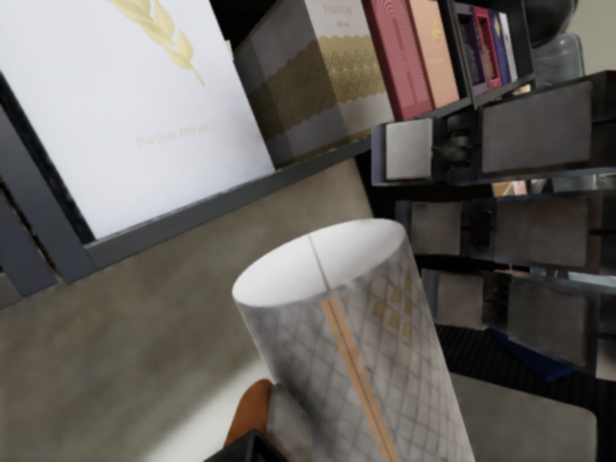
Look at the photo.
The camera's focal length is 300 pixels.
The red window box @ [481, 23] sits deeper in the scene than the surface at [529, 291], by 55.4 cm.
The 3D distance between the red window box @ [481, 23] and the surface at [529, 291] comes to 81.0 cm.
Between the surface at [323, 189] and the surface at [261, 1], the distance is 33.4 cm.
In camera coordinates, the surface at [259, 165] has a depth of 22.2 cm.
